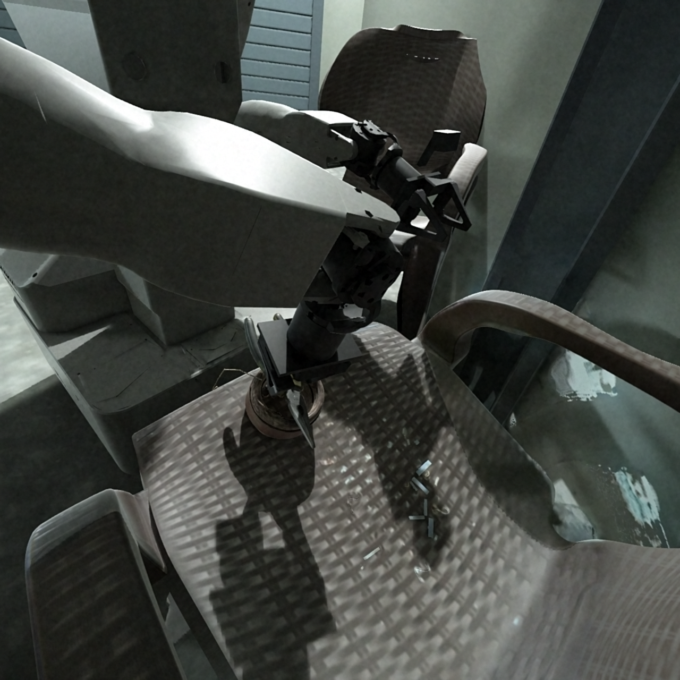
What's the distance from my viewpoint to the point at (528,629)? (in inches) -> about 15 inches
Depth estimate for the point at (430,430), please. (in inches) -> about 22 inches
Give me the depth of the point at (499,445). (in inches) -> about 22 inches
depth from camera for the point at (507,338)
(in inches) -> about 34 inches
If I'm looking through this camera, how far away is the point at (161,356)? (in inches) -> about 27 inches
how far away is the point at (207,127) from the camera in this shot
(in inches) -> about 9 inches
